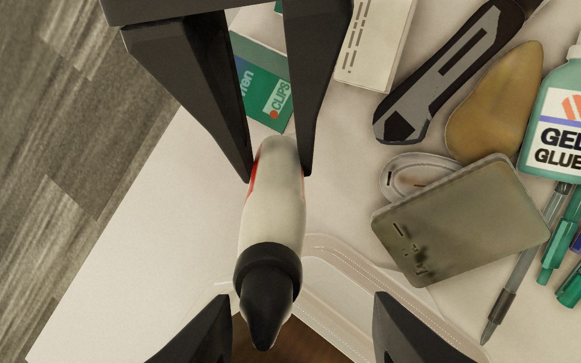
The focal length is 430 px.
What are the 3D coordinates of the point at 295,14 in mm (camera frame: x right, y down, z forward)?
(1, -47, 119)

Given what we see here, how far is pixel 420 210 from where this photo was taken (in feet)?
0.992

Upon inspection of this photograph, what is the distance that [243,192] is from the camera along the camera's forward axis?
0.381m

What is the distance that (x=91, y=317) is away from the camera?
18.31 inches

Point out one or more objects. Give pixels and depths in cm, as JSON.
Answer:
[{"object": "grey pen", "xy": [506, 296], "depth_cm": 31.3}, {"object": "green pen", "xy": [551, 261], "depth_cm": 29.9}, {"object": "yellow-brown teardrop block", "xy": [500, 91], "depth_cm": 28.9}]

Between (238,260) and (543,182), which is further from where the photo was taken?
(543,182)

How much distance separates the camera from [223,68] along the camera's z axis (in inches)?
6.93

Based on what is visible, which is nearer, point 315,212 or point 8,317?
point 315,212

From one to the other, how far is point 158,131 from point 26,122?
51.5cm

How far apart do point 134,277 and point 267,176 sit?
1.119 ft

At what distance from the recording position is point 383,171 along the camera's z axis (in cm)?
32.2

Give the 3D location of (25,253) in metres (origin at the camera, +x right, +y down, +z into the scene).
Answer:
(-0.947, 0.259, 1.531)

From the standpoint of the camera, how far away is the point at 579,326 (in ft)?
1.016

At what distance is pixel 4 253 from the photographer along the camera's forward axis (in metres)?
1.565

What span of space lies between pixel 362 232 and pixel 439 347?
0.906 feet

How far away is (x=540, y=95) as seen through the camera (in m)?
0.279

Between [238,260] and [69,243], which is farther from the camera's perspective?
[69,243]

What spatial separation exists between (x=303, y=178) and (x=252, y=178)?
20 millimetres
